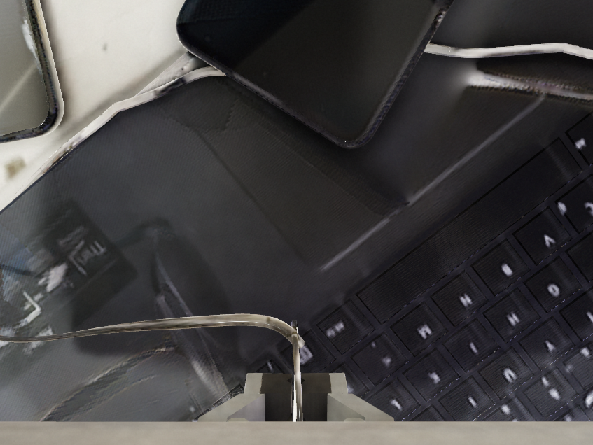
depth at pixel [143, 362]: 24.2 centimeters.
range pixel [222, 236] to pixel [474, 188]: 9.4 centimeters.
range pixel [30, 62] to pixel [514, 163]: 17.6 centimeters.
